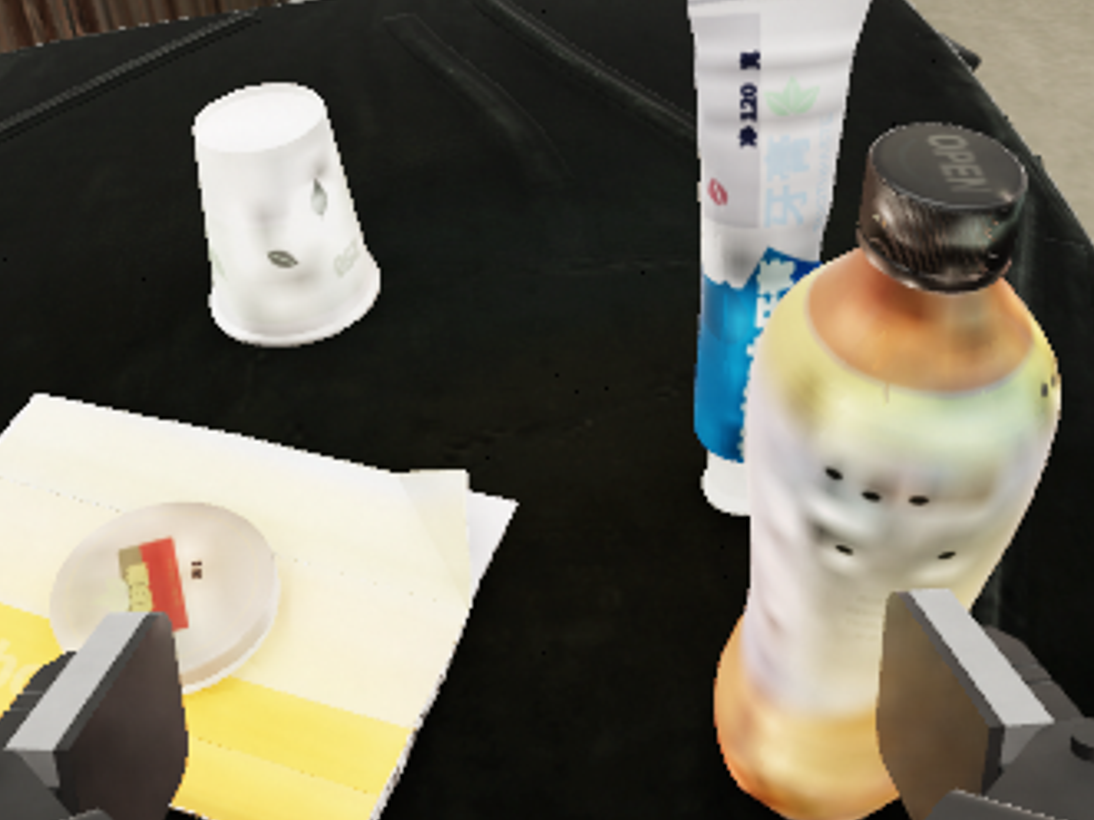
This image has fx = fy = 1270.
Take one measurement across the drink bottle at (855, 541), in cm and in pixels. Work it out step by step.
Real span: about 5.5 cm
Endpoints: (750, 519), (991, 570)
Span in the image = sqrt((991 - 750)^2 + (570 - 519)^2) = 246 px
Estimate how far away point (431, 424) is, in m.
0.48
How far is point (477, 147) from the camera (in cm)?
61.7
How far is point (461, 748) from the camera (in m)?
0.38
